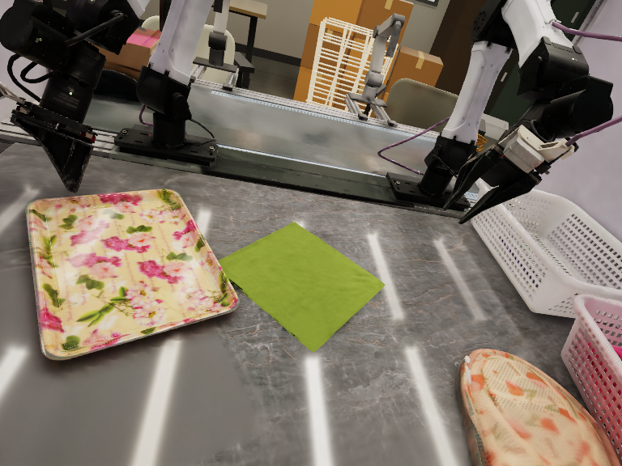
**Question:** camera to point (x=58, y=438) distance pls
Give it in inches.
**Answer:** 13.4 inches

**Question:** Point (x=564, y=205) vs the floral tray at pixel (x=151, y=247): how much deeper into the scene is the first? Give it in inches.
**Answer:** 12.5 inches

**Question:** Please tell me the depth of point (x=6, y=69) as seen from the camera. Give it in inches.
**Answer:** 29.1 inches

